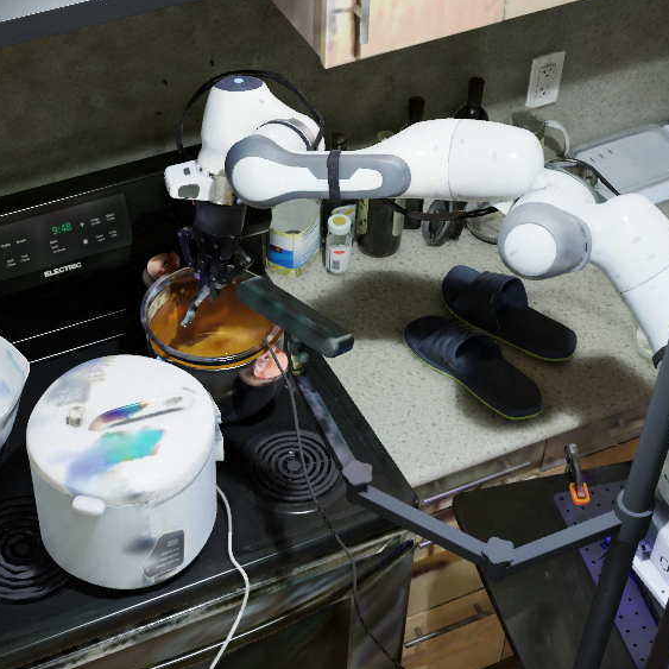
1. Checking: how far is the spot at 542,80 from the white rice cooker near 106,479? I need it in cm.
127 cm
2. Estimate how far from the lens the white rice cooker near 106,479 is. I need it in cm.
188 cm
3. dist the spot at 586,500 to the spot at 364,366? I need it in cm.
45 cm
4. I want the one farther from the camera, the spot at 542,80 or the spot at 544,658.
The spot at 542,80
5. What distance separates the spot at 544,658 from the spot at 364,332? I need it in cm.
71 cm
